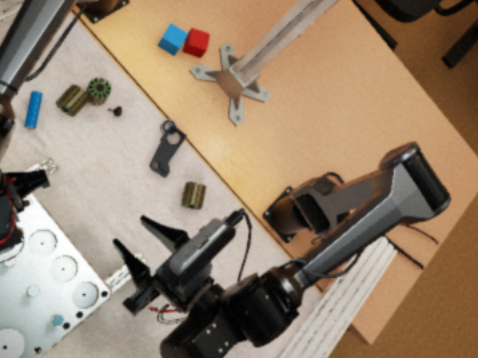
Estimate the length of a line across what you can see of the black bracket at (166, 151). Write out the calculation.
Real size ≈ 9.6 cm
Edges: (156, 173), (178, 128)
Apparent size = √((178 - 156)² + (173 - 128)²) = 50 px
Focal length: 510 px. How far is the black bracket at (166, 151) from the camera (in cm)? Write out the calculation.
Distance from the camera = focal length · real size / apparent size = 510 · 9.6 / 50 = 97.9 cm
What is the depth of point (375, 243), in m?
1.128
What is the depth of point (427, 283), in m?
2.119
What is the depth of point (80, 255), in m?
0.805
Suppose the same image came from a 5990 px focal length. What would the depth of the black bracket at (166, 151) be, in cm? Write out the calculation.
Distance from the camera = focal length · real size / apparent size = 5990 · 9.6 / 50 = 1150.1 cm
